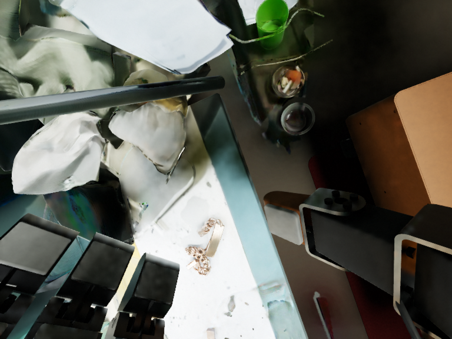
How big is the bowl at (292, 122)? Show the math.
True size ≈ 9.2 cm
Edges: (286, 107), (309, 129)
Apparent size = √((309 − 286)² + (129 − 107)²) = 32 px
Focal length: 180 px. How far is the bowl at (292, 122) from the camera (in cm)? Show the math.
Distance = focal length × true size ÷ apparent size = 180 × 9.2 ÷ 32 = 51.7 cm
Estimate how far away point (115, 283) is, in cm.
11.6
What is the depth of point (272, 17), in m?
0.54
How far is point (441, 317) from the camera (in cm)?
6.4
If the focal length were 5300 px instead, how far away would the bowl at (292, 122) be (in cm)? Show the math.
Distance = focal length × true size ÷ apparent size = 5300 × 9.2 ÷ 32 = 1523.7 cm
